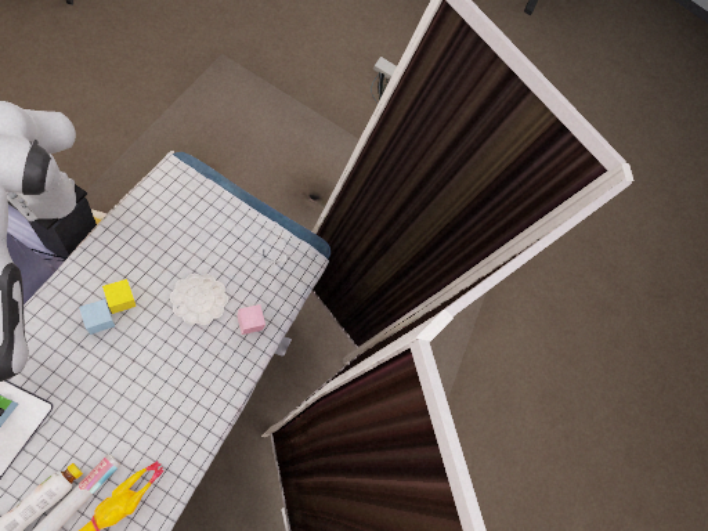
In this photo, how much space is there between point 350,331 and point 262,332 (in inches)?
25.84

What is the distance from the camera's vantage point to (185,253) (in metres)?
1.597

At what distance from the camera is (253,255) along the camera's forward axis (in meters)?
1.668

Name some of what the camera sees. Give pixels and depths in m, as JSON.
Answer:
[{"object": "plastic food wrap roll", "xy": [96, 476], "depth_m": 1.249}, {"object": "yellow cube", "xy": [120, 302], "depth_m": 1.409}, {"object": "white bottle", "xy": [40, 504], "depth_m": 1.181}, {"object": "table", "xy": [252, 201], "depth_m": 1.750}, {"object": "rubber chicken", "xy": [123, 506], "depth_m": 1.227}, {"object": "white paint palette", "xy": [202, 302], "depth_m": 1.550}]

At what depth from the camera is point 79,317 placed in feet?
4.667

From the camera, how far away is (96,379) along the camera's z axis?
137.3 cm

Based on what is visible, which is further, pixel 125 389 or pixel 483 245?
pixel 125 389

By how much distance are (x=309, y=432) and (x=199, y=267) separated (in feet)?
2.247

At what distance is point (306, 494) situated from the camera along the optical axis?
4.554 ft

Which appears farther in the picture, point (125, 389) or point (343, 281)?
point (343, 281)

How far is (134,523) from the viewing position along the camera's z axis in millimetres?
1273

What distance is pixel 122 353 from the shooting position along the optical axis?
1.419m

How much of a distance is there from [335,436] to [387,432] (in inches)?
11.94

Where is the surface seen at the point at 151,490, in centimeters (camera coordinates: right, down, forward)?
(-56.2, 62.3, 131.2)

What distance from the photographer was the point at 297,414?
135.1 centimetres

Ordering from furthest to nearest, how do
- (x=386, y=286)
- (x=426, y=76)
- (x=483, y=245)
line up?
1. (x=386, y=286)
2. (x=483, y=245)
3. (x=426, y=76)

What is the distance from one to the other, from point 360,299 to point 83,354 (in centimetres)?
98.2

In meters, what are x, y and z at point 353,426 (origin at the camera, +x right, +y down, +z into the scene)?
(-0.001, 0.304, 0.894)
